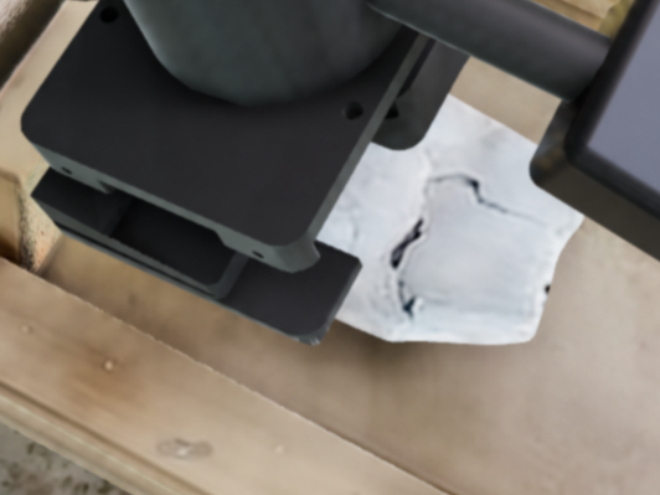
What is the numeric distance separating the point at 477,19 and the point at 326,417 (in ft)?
0.52

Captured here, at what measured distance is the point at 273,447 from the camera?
345 mm

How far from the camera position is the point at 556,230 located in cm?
34.5

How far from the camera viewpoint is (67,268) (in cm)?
38.0

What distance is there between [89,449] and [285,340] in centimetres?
5.8

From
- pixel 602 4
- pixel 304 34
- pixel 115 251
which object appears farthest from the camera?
pixel 602 4

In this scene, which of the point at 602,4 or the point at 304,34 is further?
the point at 602,4

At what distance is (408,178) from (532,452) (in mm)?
80

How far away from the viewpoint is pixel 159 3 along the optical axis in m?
0.23

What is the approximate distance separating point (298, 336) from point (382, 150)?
0.10 meters

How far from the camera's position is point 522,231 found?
1.130 ft

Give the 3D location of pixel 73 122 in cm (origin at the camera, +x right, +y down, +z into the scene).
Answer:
(-5.0, -2.5, 26.6)

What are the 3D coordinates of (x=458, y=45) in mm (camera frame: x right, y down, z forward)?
(23, -36, 239)

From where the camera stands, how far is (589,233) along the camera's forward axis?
0.37 m

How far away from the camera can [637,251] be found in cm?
37.2

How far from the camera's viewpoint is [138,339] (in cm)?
35.6

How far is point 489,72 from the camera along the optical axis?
391mm

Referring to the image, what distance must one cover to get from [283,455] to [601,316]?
0.10 meters

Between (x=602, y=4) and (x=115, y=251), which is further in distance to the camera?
(x=602, y=4)

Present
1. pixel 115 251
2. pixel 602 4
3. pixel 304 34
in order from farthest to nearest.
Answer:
pixel 602 4 > pixel 115 251 > pixel 304 34

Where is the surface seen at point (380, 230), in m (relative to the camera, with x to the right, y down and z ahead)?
(0.013, -0.005, 0.350)

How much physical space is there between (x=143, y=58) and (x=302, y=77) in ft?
0.12
